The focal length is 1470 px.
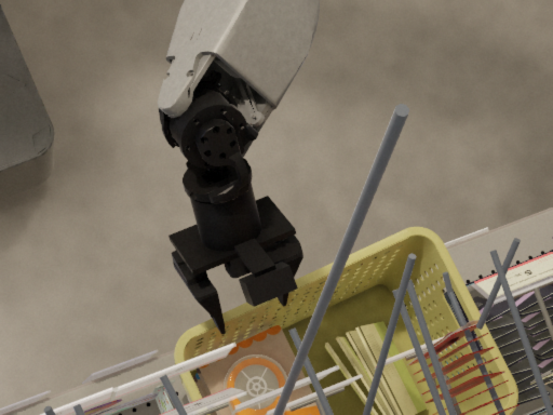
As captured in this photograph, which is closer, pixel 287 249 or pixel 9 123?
pixel 287 249

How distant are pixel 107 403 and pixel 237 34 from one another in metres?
0.52

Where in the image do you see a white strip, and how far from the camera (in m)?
(144, 383), 1.023 m

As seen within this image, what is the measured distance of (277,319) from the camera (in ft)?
5.25

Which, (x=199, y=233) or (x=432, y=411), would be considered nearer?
(x=199, y=233)

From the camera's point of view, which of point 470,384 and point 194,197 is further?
point 194,197

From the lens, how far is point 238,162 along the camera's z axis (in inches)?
49.93

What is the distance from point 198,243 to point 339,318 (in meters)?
0.38

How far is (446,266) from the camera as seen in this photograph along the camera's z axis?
1.53 meters

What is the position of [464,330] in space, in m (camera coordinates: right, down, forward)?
(0.141, 0.091, 1.097)

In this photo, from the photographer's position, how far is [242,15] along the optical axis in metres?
1.26

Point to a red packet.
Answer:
[469, 358]

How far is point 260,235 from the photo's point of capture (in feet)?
4.40

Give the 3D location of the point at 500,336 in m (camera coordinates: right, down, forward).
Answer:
(0.254, 0.146, 1.668)

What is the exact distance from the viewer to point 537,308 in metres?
1.70

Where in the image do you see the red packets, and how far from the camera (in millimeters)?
[450, 336], 1106 millimeters

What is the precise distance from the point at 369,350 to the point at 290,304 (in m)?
0.10

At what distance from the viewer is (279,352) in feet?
5.22

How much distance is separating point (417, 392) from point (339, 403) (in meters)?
0.09

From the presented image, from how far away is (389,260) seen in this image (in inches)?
63.29
